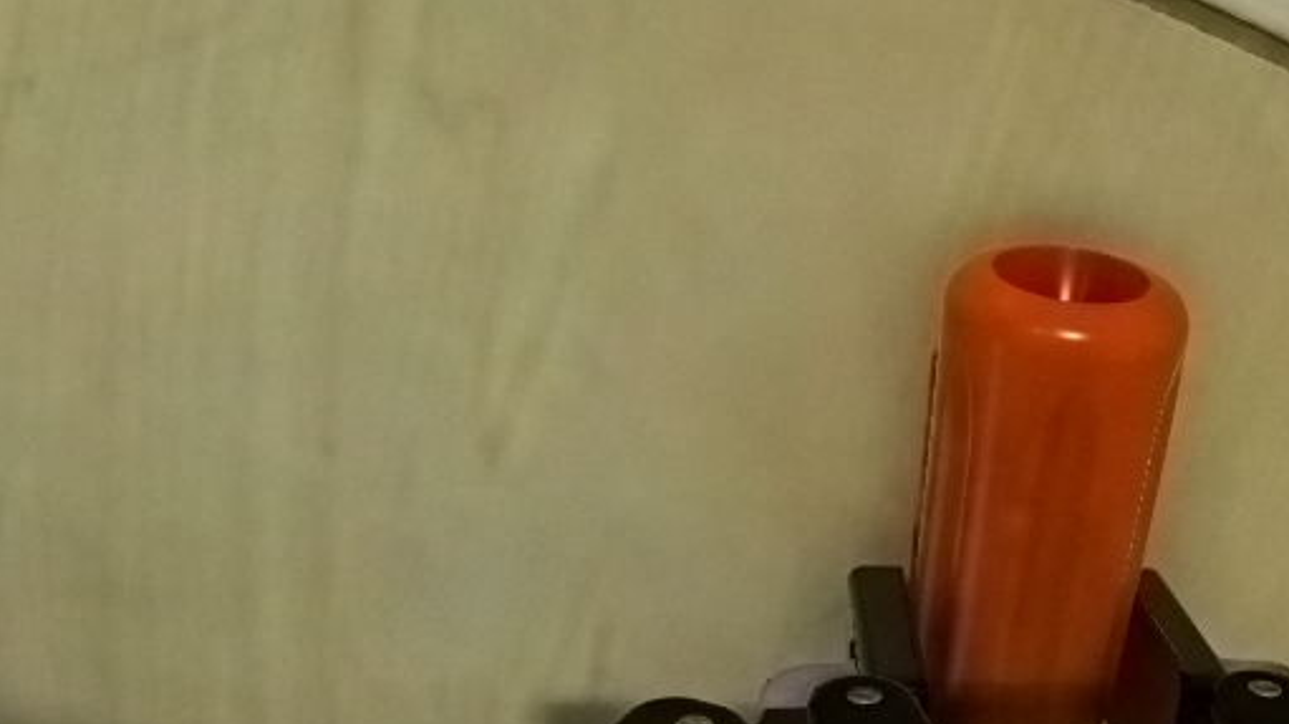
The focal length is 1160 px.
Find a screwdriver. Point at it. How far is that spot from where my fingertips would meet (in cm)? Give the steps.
Where the fingertips would meet: pixel (1001, 622), depth ≈ 16.7 cm
Screwdriver: pixel (1043, 629), depth ≈ 13.9 cm
Forward = object depth - fingertip depth = 13.9 - 16.7 = -2.8 cm
Right of the fingertips ≈ 0.0 cm
Down from the fingertips ≈ -0.3 cm
Straight-line distance = sqrt(forward^2 + right^2 + down^2) = sqrt((-2.8)^2 + 0.0^2 + (-0.3)^2) = 2.8 cm
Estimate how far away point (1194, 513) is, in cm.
17.8
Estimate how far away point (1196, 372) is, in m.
0.168
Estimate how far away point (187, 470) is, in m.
0.145
